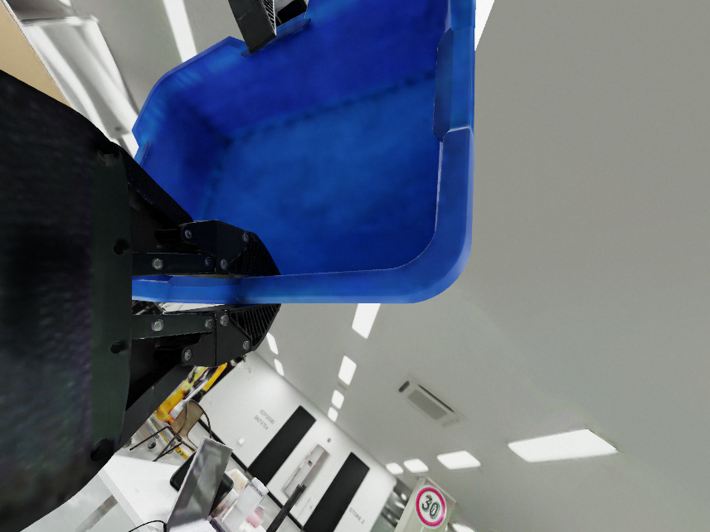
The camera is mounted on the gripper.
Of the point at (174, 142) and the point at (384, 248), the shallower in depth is the point at (384, 248).
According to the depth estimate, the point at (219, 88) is 30 centimeters from the camera.
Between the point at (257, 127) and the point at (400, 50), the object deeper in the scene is the point at (257, 127).
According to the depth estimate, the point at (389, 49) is 23 centimeters from the camera.
